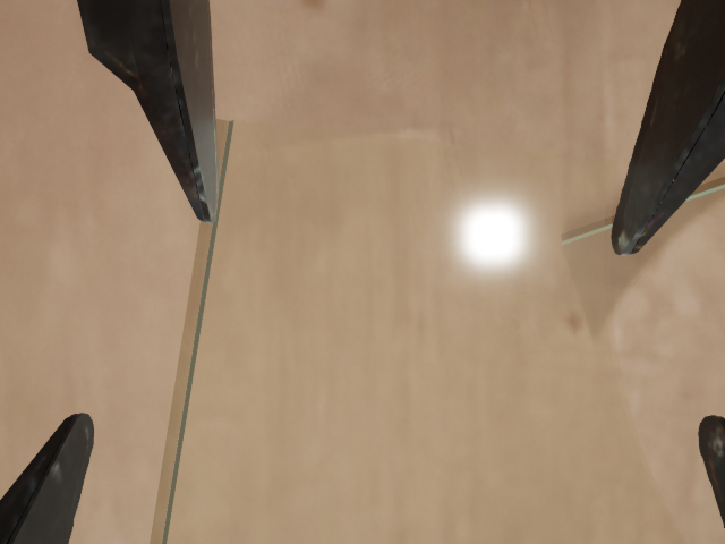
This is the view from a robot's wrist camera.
Input: Which way to the point at (x=129, y=20) from the tool tip, left or right? Format: JSON
Output: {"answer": "left"}
Input: In the direction the fingers point, how far is the point at (x=202, y=202) ahead of the jaws? [centimetres] Round it. Format: JSON
Output: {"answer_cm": 2}
Input: Determine if the point at (x=705, y=10) is positioned left of the end effector. Format: JSON
Output: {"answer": false}
Input: Which direction and how far sideways to align the fingertips with the point at (x=202, y=202)? [centimetres] Round it. Format: JSON Use signs: + is right.
Output: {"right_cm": -3}
